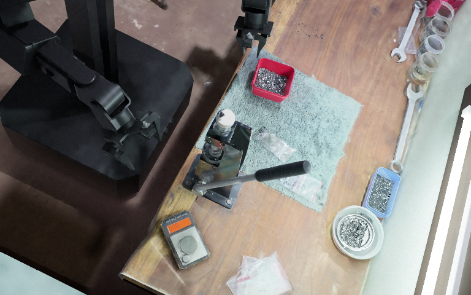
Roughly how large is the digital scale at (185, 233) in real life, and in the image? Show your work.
Real size ≈ 13.7 cm
Opposite edges: (173, 215), (195, 263)
Size in the image = √((195 - 173)² + (263 - 215)²) = 53 px
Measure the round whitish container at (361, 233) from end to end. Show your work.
Real size ≈ 9.9 cm
Opposite edges: (355, 214), (355, 250)
Size in the image = 250 - 214 = 36 px
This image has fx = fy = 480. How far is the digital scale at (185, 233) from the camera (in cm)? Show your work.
Distance from the camera = focal length · real size / size in the image = 480 · 13.7 / 53 = 124.1 cm
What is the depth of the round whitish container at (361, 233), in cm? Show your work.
Distance from the camera = focal length · real size / size in the image = 480 · 9.9 / 36 = 132.0 cm
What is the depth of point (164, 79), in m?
2.030
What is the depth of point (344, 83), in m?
1.554
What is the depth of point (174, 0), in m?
2.506
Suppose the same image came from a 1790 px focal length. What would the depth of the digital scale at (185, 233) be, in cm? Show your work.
Distance from the camera = focal length · real size / size in the image = 1790 · 13.7 / 53 = 462.7 cm
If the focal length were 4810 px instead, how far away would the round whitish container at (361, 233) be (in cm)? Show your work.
Distance from the camera = focal length · real size / size in the image = 4810 · 9.9 / 36 = 1322.8 cm
